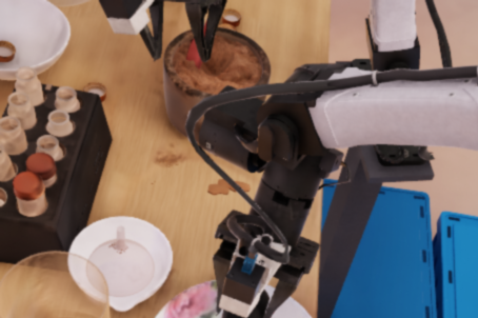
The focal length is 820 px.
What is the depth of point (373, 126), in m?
0.697
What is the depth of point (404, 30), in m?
1.030
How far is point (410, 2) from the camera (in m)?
1.001
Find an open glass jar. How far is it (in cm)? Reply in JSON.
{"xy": [42, 303], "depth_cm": 85.9}
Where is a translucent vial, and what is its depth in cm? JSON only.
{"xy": [25, 85], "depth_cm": 95.1}
